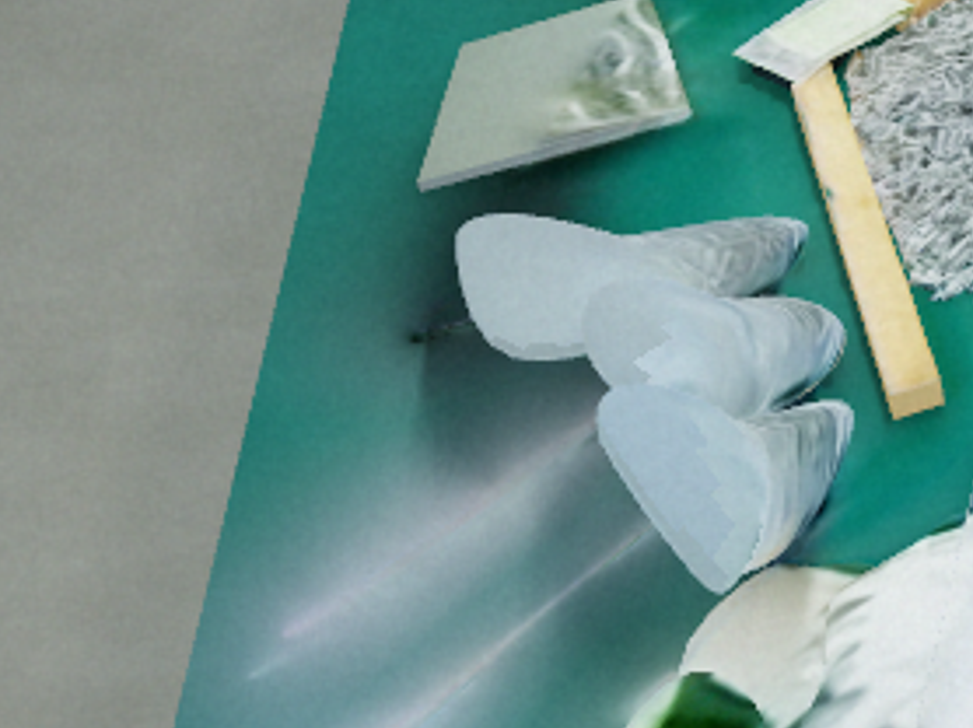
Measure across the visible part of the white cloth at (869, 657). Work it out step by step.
Actual span ≈ 6.8 cm
Opposite edges: (826, 645), (927, 675)
Span in pixels = sqrt((927 - 826)^2 + (675 - 645)^2) = 105 px
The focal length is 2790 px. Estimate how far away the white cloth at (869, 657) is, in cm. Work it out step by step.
Depth = focal length * actual span / span in pixels = 2790 * 6.8 / 105 = 180.7 cm
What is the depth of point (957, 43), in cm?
218.9
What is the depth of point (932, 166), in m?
2.094
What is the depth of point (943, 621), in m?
1.729
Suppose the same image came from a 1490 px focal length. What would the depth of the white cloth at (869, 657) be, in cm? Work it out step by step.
Depth = focal length * actual span / span in pixels = 1490 * 6.8 / 105 = 96.5 cm
